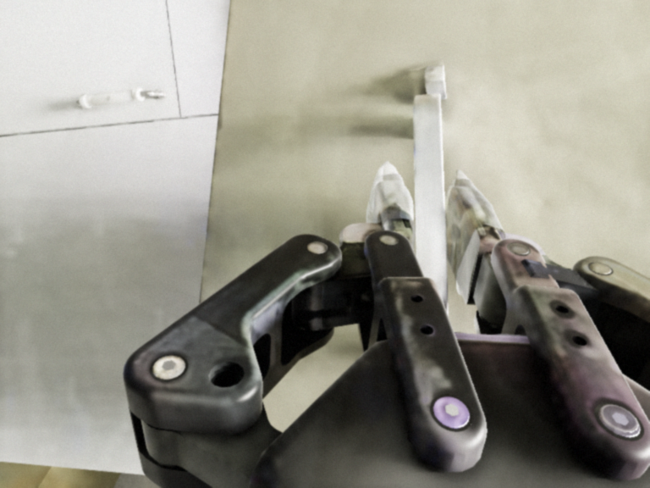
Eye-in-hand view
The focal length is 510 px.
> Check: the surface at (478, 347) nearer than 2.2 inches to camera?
Nope
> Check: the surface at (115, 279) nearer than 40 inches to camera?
Yep
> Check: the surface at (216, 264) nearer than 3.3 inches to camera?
Nope
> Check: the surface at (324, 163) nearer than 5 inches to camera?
Nope
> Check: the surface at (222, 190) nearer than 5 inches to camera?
Nope
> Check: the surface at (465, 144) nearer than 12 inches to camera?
Yep
